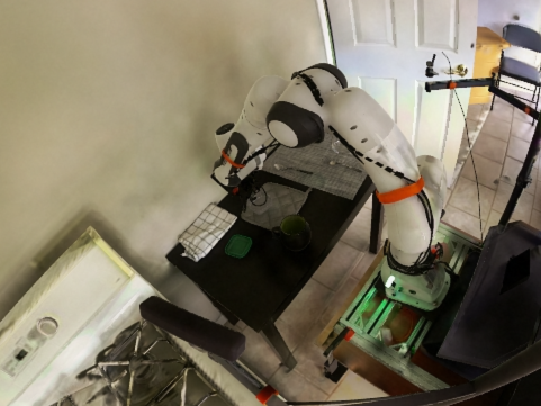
The real-world length of the white checked cloth comes to approximately 250 mm.
Seen from the camera, of the mug and the white checked cloth the further one is the white checked cloth.
Width-wise, the mug comes in at 118 mm.
